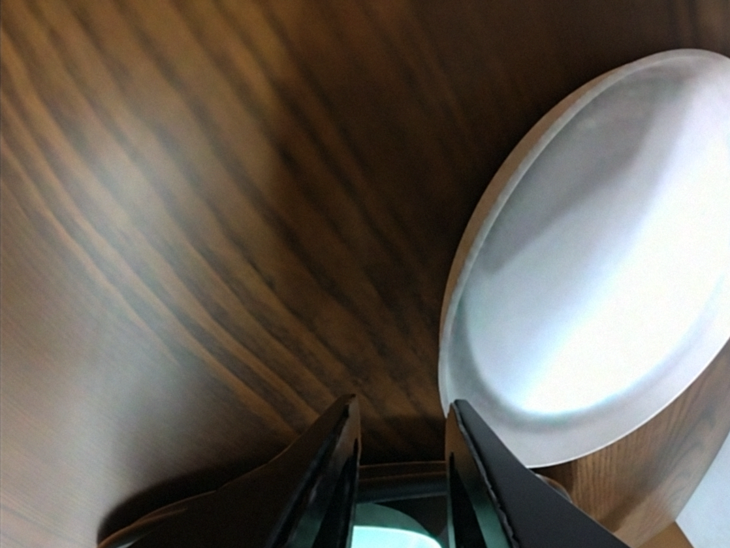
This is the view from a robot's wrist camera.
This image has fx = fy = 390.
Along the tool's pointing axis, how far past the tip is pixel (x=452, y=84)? Roughly 0.030 m ahead of the tips.
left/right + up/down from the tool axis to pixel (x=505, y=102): Needs 0.027 m to the right and 0.074 m up to point at pixel (x=505, y=102).
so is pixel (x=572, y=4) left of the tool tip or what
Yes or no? No.
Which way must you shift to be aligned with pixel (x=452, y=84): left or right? That's right.
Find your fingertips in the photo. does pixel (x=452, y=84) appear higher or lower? In the photo, pixel (x=452, y=84) appears higher than the fingertips.
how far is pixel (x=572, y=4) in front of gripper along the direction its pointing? 0.037 m or so.
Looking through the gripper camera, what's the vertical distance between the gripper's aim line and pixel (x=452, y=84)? Shift 0.077 m up to line up.
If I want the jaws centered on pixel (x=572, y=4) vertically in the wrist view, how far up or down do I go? It's 0.105 m up.
